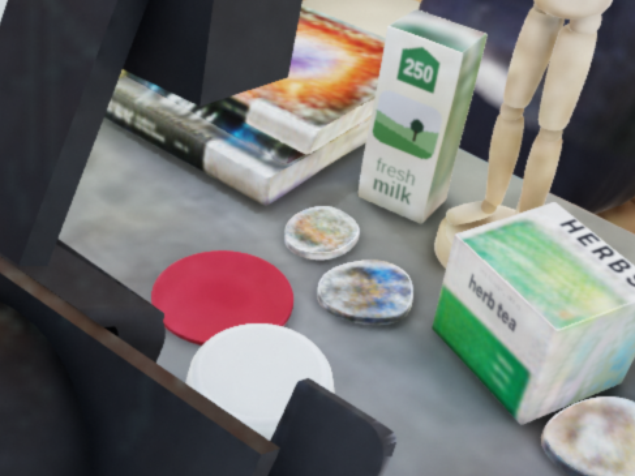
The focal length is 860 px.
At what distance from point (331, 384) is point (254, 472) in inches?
4.32

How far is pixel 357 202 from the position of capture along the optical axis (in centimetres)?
62.4

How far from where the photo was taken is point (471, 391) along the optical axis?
49.1cm

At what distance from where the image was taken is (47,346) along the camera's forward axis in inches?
5.48

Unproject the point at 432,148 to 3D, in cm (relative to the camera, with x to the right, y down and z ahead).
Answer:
(7.5, -5.9, 57.4)

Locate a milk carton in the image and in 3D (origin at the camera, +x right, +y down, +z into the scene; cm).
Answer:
[429, 119], at (7.2, -7.6, 56.6)

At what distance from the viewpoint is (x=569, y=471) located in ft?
1.474

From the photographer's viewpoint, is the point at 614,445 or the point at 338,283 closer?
the point at 614,445

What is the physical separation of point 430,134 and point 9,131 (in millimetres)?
462

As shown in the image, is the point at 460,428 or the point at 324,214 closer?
the point at 460,428

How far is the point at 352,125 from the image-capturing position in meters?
0.640

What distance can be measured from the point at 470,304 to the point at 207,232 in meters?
0.191

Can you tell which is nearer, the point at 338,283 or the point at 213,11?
the point at 213,11

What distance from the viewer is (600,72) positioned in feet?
3.323

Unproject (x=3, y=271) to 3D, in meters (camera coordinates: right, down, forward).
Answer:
(-0.055, 0.006, 0.147)

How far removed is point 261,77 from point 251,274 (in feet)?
1.364

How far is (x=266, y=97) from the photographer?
2.080 ft

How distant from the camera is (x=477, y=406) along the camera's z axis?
0.483m
